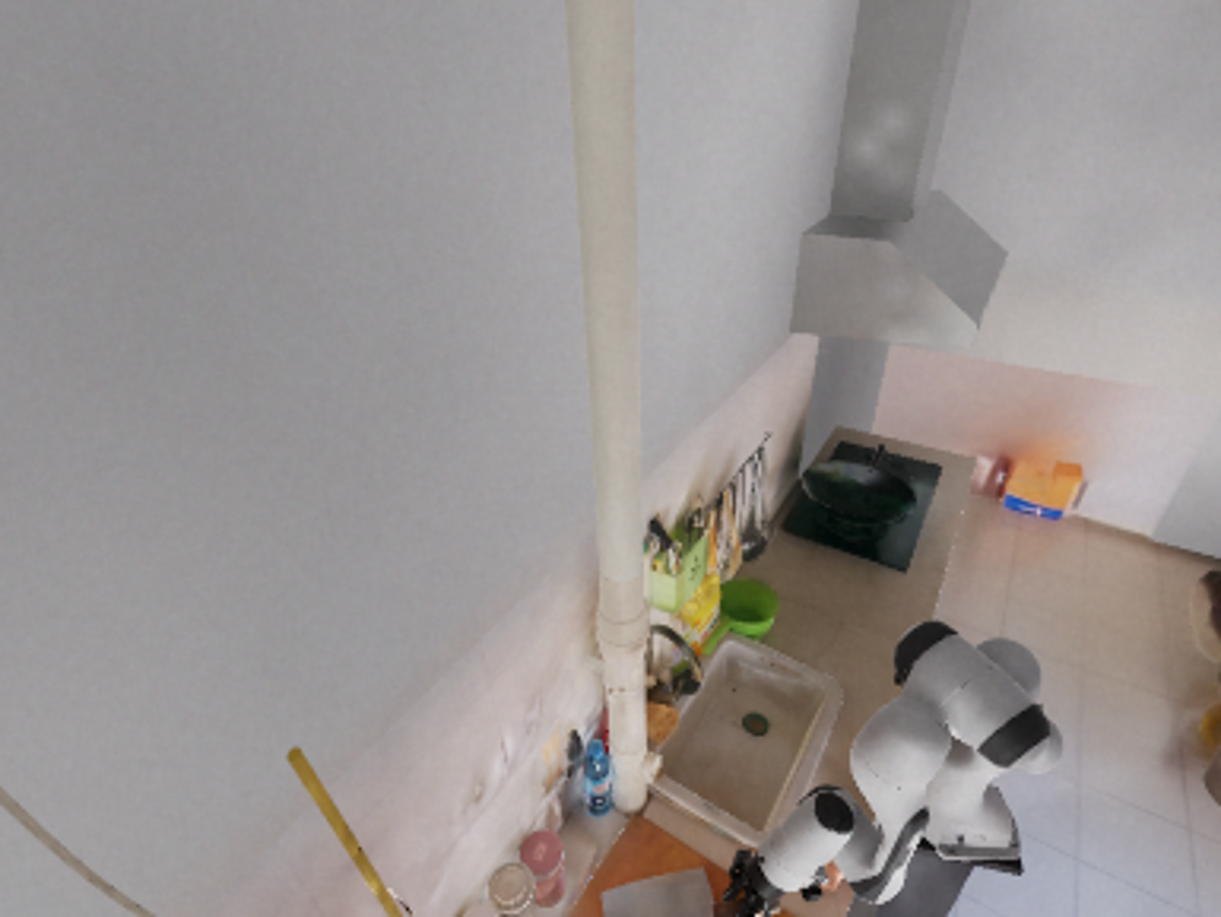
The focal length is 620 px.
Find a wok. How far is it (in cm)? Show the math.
Pixel: (848, 480)
Edges: (816, 504), (902, 479)
Size in pixels = sqrt((902 - 816)^2 + (504 - 479)^2) = 90 px
Physical size ≈ 31.8 cm
Depth = focal length * physical size / size in pixels = 620 * 31.8 / 90 = 219.1 cm
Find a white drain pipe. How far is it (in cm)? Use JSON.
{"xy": [613, 347], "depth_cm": 79.1}
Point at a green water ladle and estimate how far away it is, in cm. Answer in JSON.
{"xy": [746, 598], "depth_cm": 187.6}
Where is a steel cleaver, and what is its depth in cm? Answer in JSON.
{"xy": [651, 915], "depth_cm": 118.9}
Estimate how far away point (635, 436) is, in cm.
87.6
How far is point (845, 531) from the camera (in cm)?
215.4
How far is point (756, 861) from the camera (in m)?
1.118
